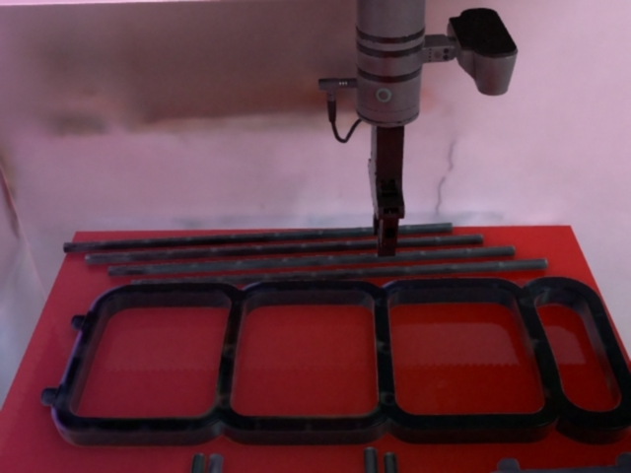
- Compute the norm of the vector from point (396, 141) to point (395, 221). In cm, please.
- 7.6 centimetres
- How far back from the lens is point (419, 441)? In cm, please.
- 60.8 centimetres
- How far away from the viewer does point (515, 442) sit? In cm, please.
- 60.8 centimetres
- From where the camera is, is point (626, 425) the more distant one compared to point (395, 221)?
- no
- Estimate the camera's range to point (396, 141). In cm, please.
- 65.7 centimetres
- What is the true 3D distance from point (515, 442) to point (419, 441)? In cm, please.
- 7.9 centimetres
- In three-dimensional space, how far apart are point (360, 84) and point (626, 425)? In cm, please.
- 35.4 centimetres
